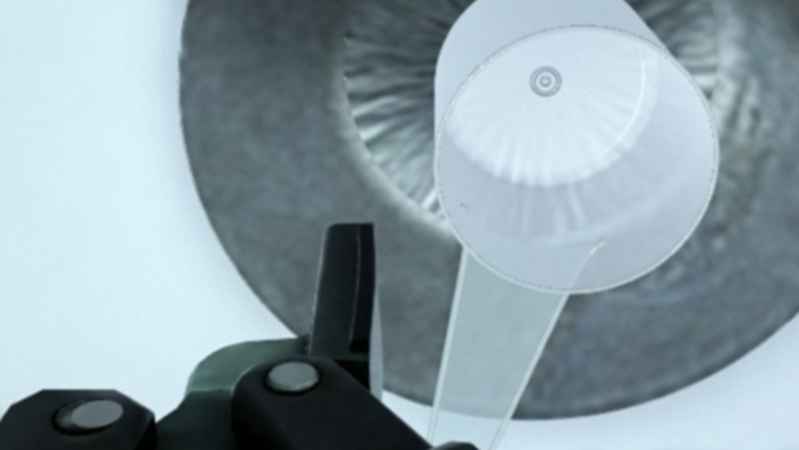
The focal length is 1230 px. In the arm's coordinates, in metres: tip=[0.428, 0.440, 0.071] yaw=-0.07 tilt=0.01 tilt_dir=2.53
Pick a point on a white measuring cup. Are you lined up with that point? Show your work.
White measuring cup: pixel (576, 196)
Where the gripper would land: (555, 85)
Gap right in the image ≈ 0.004 m
Gap up in the image ≈ -0.021 m
Image right, in the arm's axes = (cos(yaw), sin(yaw)) = (cos(-0.07), sin(-0.07)) = (0.998, -0.070)
Image up, in the arm's axes = (-sin(yaw), cos(yaw)) = (0.070, 0.998)
Move = gap right * image right + gap up * image up = 0.004 * (0.998, -0.070) + (-0.021) * (0.070, 0.998) = (0.003, -0.021) m
Target = tip + move = (0.428, 0.440) + (0.003, -0.021) = (0.431, 0.419) m
Distance to move = sqrt(0.003^2 + (-0.021)^2) = 0.021 m
Lined up (within 0.02 m)? 0.021 >= 0.02, so no
